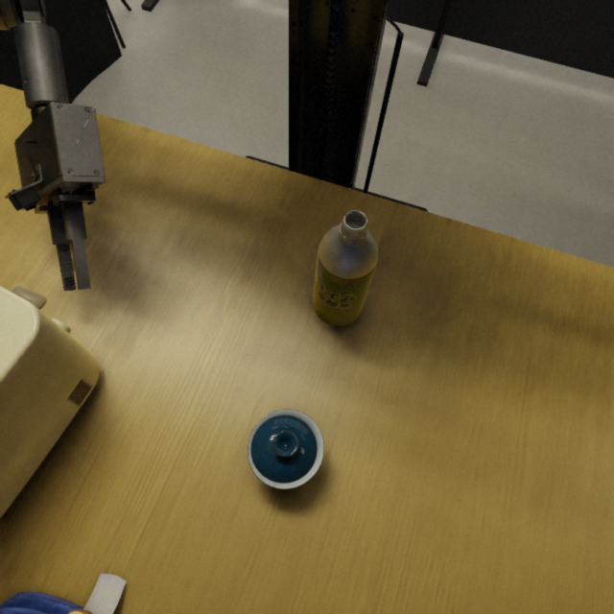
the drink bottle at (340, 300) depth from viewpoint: 56.8 cm
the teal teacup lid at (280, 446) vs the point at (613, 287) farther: the point at (613, 287)
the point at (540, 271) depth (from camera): 68.9 cm
